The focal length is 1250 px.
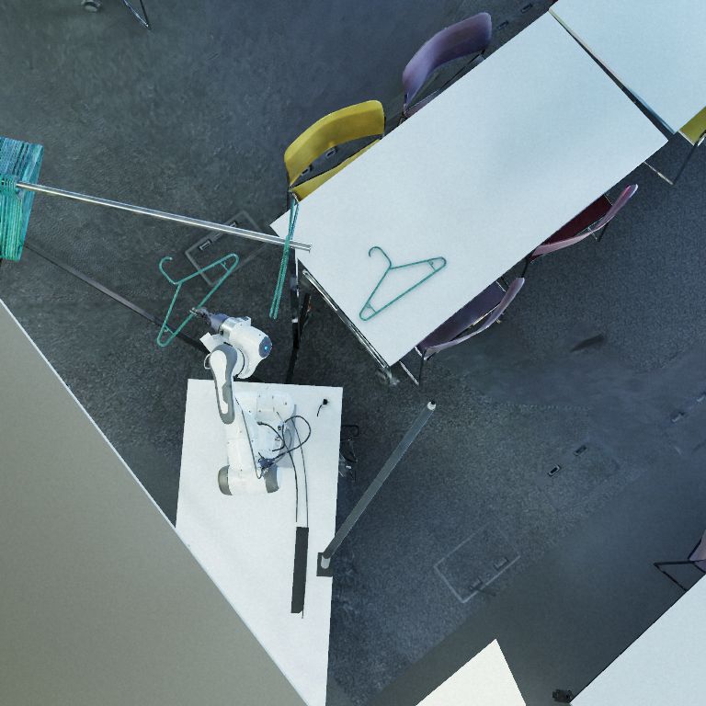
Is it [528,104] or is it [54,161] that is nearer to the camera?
[528,104]

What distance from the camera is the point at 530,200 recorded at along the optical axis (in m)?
5.065

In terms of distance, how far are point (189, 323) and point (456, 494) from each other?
1422mm

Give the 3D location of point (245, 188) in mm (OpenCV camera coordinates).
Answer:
(-498, -762, 5814)

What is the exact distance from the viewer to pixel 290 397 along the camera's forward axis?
444.1cm

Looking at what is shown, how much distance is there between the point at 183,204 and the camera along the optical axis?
18.985ft

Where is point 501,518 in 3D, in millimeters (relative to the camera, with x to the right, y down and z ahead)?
(654, 727, 5509)

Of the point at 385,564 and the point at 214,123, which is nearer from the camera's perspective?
the point at 385,564

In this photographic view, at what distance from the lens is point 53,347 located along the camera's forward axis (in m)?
5.615

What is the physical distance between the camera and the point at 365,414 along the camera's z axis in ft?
18.351

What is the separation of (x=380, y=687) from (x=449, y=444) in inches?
42.94

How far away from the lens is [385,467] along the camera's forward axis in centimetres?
421.7

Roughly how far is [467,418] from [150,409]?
4.644ft

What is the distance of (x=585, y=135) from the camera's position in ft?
16.850

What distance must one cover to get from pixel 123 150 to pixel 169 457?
1.464m

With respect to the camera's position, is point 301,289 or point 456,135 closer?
point 456,135

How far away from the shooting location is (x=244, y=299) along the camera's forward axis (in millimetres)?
5694
